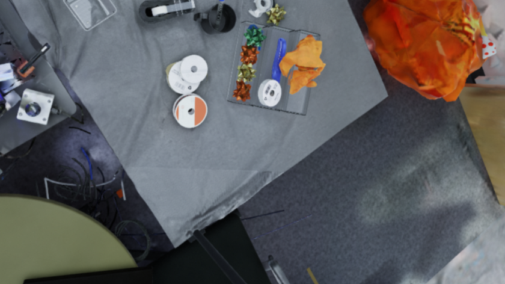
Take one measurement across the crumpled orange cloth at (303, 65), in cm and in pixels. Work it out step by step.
Physical span ≈ 13.4 cm
Edges: (297, 45), (311, 87)
Span in the image = √((311 − 297)² + (87 − 45)²) = 44 px
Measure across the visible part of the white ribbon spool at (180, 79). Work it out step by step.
Physical span ≈ 10.4 cm
Edges: (168, 66), (191, 92)
Span in the image = √((191 − 168)² + (92 − 66)²) = 35 px
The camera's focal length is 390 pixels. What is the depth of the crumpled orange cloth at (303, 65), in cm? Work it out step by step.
Depth = focal length × physical span ÷ span in the image = 390 × 13.4 ÷ 44 = 118.8 cm
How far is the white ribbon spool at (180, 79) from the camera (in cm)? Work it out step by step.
Depth = focal length × physical span ÷ span in the image = 390 × 10.4 ÷ 35 = 115.9 cm
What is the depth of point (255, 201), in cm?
207.0
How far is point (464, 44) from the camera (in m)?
2.016
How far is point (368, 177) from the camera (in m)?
2.292
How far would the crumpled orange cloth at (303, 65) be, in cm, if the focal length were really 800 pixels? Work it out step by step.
Depth = focal length × physical span ÷ span in the image = 800 × 13.4 ÷ 44 = 243.6 cm
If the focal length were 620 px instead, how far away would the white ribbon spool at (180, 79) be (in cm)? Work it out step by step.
Depth = focal length × physical span ÷ span in the image = 620 × 10.4 ÷ 35 = 184.2 cm
